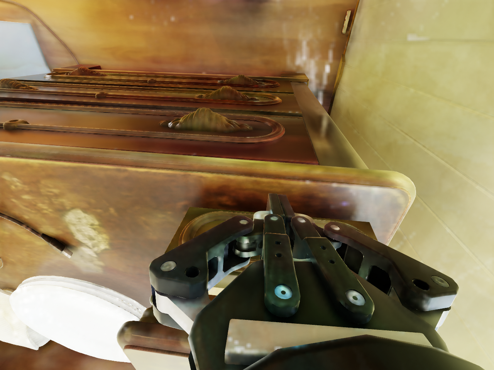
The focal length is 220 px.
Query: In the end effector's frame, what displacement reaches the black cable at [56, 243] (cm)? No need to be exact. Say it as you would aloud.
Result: left by twenty-eight centimetres / down by eleven centimetres / forward by ten centimetres
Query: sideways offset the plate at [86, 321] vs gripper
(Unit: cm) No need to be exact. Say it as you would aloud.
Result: left by thirty-one centimetres
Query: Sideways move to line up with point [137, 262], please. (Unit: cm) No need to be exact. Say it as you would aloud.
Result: left by eighteen centimetres
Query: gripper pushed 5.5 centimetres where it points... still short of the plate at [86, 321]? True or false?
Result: true
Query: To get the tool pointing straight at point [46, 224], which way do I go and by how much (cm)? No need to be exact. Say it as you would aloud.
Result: left by twenty-nine centimetres / down by eight centimetres
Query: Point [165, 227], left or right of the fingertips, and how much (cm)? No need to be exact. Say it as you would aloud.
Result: left by twelve centimetres
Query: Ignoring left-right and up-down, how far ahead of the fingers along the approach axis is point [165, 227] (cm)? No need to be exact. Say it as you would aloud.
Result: eight centimetres
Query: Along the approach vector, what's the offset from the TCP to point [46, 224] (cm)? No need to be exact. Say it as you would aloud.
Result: ten centimetres
